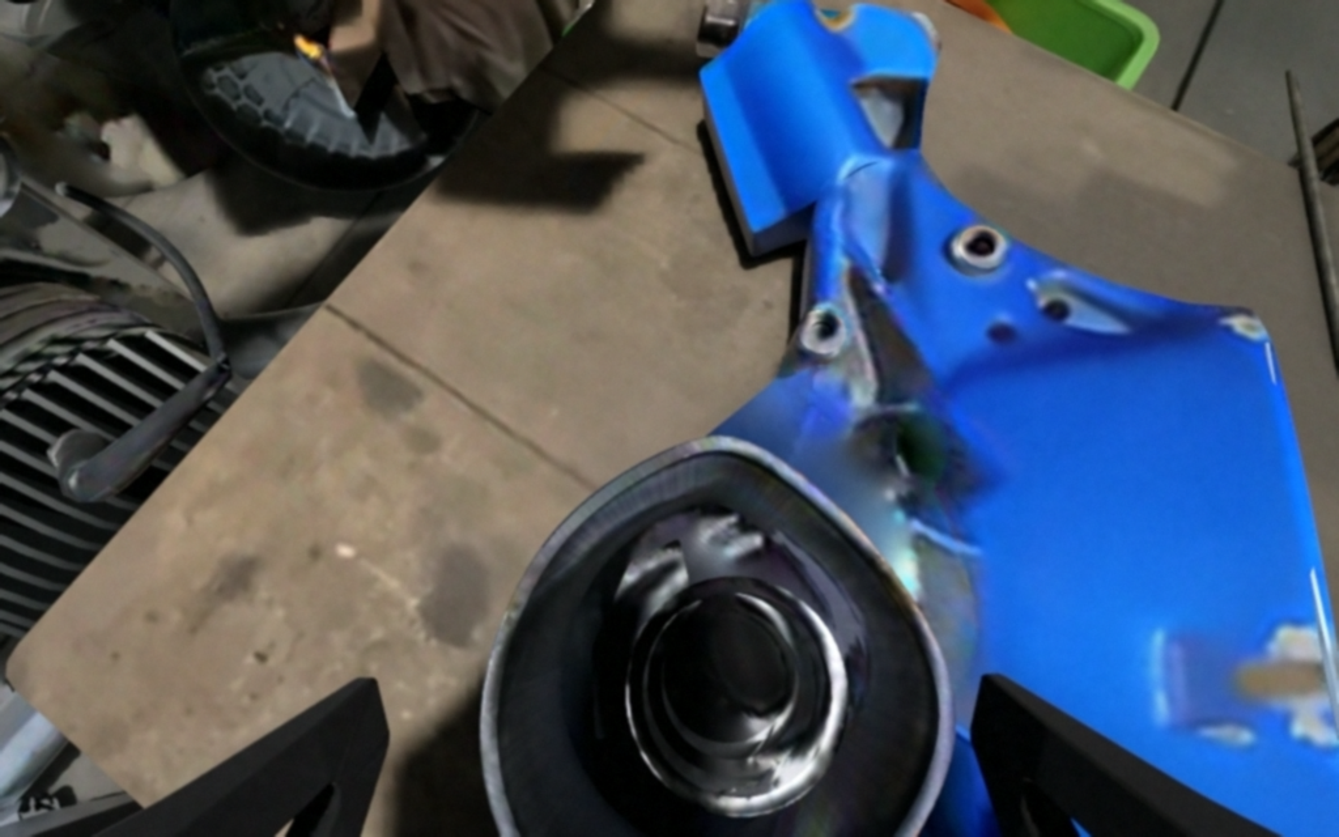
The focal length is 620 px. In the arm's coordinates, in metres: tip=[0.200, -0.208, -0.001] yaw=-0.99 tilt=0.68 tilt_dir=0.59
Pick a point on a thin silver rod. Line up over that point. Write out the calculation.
Thin silver rod: pixel (1329, 284)
Spot straight below the gripper: (678, 687)
Error right in the image ≈ 0.236 m
Error up in the image ≈ 0.128 m
Image right, in the arm's axes = (cos(yaw), sin(yaw)) = (cos(-0.99), sin(-0.99)) = (0.549, -0.836)
Image up, in the arm's axes = (-sin(yaw), cos(yaw)) = (0.836, 0.549)
Move = error right * image right + error up * image up = 0.236 * (0.549, -0.836) + 0.128 * (0.836, 0.549) = (0.237, -0.127) m
Target = tip + move = (0.200, -0.208) + (0.237, -0.127) = (0.437, -0.335) m
Length of the move = sqrt(0.237^2 + (-0.127)^2) = 0.269 m
Lined up before moving (within 0.02 m)? 0.269 >= 0.02, so no
